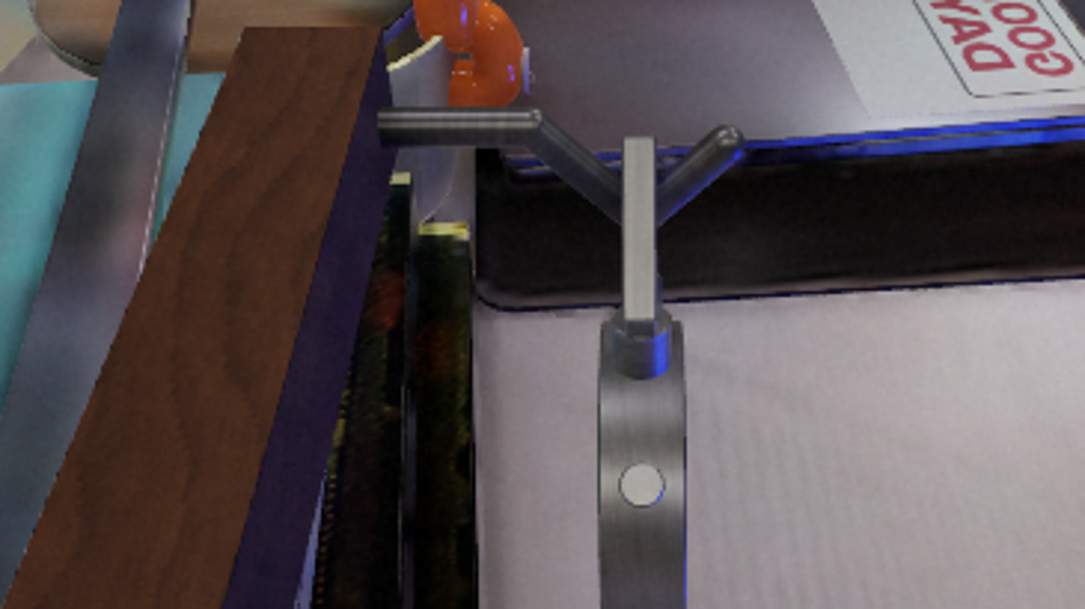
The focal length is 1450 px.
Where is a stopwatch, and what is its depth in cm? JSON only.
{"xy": [655, 405], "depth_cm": 16.4}
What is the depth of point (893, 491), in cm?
41.5
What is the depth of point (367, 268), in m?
0.138
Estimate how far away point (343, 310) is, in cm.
12.8
